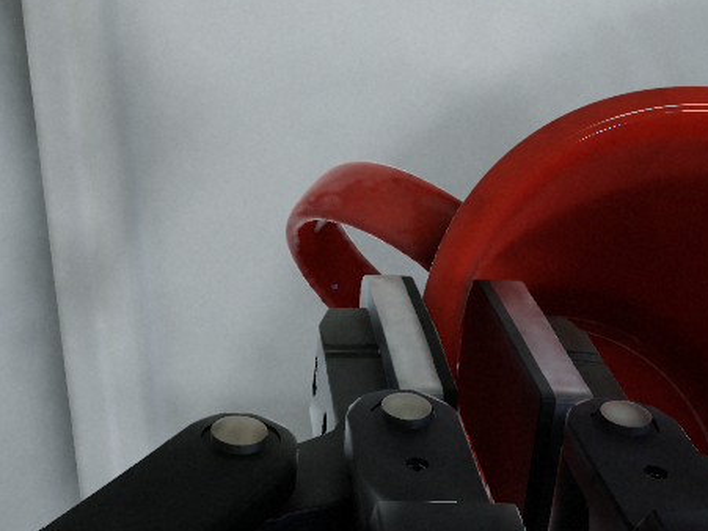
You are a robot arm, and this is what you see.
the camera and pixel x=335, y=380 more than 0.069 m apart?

Yes.

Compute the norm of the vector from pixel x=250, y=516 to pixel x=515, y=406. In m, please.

0.046

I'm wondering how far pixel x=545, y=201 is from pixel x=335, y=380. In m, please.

0.057

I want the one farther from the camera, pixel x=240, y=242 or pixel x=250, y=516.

pixel x=240, y=242

